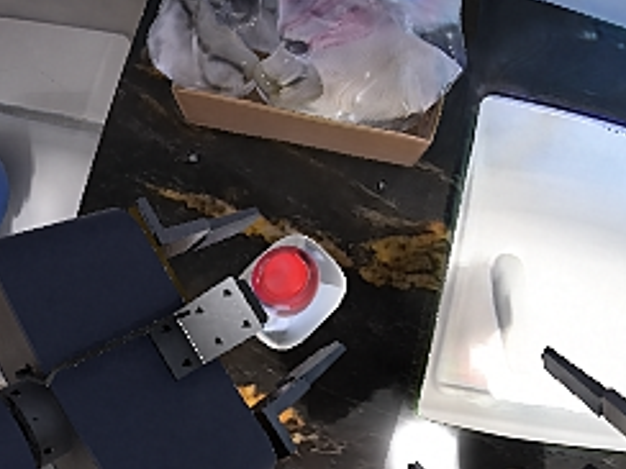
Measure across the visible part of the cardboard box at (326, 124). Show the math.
Real span ~ 24.1 cm
Edges: (184, 117), (435, 131)
Span in pixels = sqrt((435 - 184)**2 + (131 - 117)**2) = 251 px
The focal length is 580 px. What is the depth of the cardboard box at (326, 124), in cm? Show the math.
Distance from the camera = focal length * real span / span in pixels = 580 * 24.1 / 251 = 55.7 cm
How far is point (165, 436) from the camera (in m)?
0.23
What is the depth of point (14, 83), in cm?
102.4
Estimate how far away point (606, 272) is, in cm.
65.0
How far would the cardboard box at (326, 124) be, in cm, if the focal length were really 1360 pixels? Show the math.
Distance from the camera = focal length * real span / span in pixels = 1360 * 24.1 / 251 = 130.6 cm
